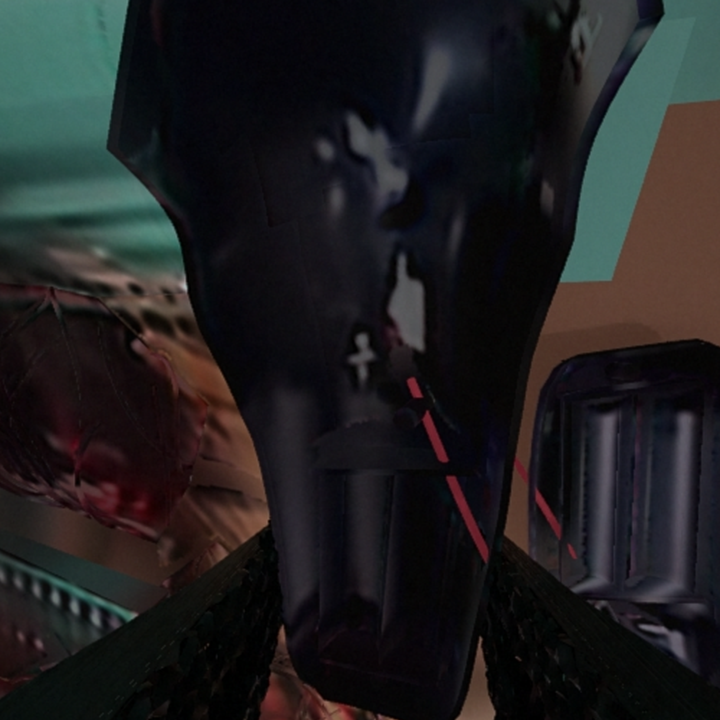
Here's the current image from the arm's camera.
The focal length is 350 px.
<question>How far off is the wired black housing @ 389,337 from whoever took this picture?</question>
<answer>Approximately 3.5 inches</answer>
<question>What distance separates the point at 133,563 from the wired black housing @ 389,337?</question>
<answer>Approximately 5.9 inches</answer>
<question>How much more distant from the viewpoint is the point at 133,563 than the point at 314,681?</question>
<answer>Approximately 2.6 inches</answer>
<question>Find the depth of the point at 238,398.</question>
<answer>Approximately 2.8 inches</answer>
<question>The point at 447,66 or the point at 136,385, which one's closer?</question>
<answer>The point at 447,66</answer>
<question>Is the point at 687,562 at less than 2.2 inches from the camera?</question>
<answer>Nope</answer>
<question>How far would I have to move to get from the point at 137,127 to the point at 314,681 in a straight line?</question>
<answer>Approximately 4.7 inches</answer>
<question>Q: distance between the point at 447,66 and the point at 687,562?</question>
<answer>Approximately 4.9 inches</answer>
